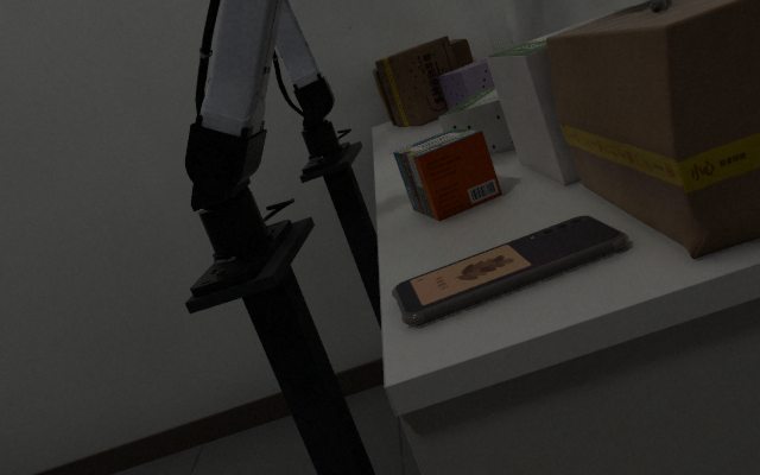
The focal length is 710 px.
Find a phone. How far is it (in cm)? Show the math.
Pixel: (494, 267)
Edges: (399, 307), (613, 228)
Span in pixels = √((613 - 399)² + (307 - 228)²) = 228 px
Actual span ≈ 16.4 cm
Depth = focal length × actual span / span in pixels = 710 × 16.4 / 228 = 51.1 cm
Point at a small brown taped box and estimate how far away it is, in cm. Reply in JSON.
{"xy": [409, 70], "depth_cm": 151.3}
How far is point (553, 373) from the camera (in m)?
0.44
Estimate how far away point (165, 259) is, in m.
1.96
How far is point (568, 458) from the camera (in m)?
0.45
